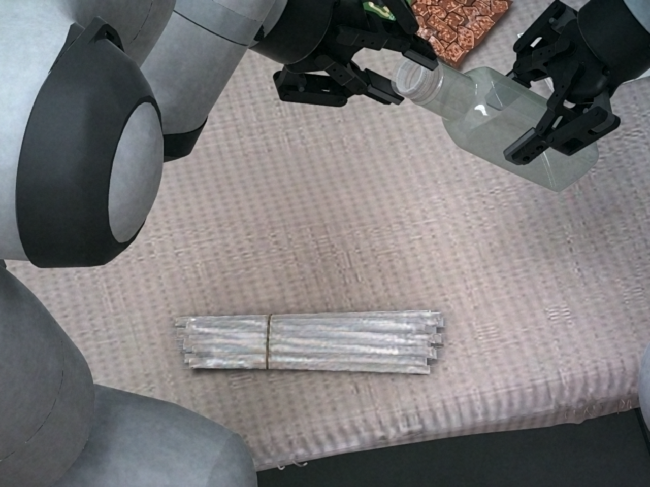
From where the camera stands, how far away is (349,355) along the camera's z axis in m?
1.53

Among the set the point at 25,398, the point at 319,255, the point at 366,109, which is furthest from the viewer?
the point at 366,109

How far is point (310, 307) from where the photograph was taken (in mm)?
1574

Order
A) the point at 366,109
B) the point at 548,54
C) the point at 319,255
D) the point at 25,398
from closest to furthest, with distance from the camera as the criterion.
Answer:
the point at 25,398
the point at 548,54
the point at 319,255
the point at 366,109

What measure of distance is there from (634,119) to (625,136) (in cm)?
2.3

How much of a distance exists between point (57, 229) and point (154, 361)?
76.8 centimetres

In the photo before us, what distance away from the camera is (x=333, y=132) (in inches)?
66.80

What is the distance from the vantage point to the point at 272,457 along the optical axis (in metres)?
1.50

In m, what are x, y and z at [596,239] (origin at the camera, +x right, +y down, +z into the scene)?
(0.249, -0.003, 1.605)

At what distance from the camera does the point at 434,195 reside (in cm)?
164.5

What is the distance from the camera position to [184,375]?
1.54 m

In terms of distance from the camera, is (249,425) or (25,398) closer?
(25,398)

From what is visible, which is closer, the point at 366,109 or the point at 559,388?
the point at 559,388

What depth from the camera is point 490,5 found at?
1.77m

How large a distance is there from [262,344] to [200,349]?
5.5cm

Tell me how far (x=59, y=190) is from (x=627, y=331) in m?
0.86

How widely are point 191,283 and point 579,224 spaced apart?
36.1 cm

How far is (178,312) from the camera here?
5.173 ft

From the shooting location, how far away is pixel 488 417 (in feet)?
4.96

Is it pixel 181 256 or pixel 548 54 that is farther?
pixel 181 256

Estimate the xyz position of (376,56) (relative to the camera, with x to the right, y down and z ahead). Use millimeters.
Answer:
(52, -188, 1755)

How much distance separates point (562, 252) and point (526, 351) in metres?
0.12

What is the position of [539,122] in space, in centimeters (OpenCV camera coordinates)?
(17.9, -10.1, 146.2)
